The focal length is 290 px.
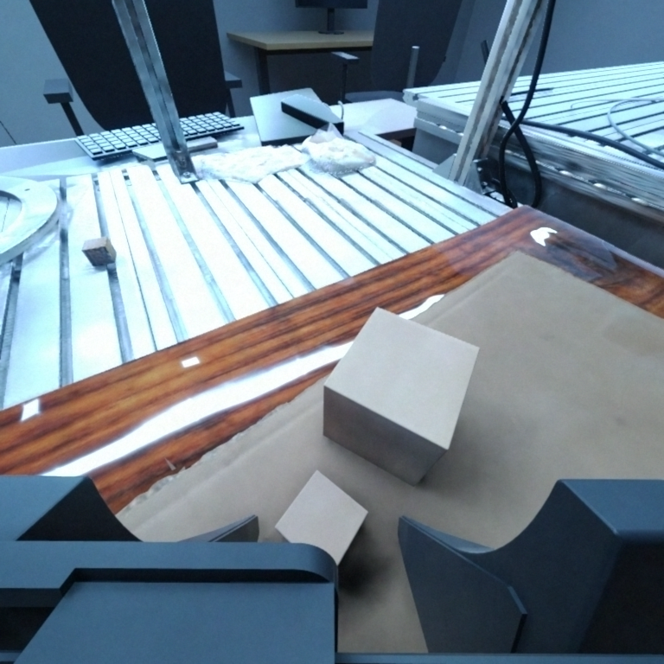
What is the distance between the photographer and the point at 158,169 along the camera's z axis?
1.511 feet

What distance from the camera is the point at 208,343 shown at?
9.18 inches

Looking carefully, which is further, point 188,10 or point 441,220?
point 188,10

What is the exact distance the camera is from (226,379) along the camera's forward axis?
0.212 m

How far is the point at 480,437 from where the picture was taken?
178 mm

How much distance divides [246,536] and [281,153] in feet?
1.817

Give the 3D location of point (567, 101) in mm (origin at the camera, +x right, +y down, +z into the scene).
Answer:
(423, -414, 526)

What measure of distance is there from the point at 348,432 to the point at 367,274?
182 mm

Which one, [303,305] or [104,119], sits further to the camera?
[104,119]

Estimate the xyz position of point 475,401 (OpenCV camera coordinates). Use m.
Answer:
(0.095, 0.046, 0.193)

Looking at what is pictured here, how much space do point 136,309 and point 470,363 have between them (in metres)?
0.269

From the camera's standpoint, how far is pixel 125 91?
932 millimetres

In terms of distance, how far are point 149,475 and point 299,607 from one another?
0.181m

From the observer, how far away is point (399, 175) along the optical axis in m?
0.464

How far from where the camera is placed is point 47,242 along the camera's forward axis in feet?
1.056

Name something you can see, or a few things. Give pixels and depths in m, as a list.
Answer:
- black angular slab [319,111]: 0.577 m
- crumpled white mound [347,153]: 0.477 m
- crumpled white sheet [255,167]: 0.461 m
- large block [387,404]: 0.129 m
- small block [331,526]: 0.124 m

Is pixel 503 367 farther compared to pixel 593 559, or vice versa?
pixel 503 367

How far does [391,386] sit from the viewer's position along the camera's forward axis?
0.135m
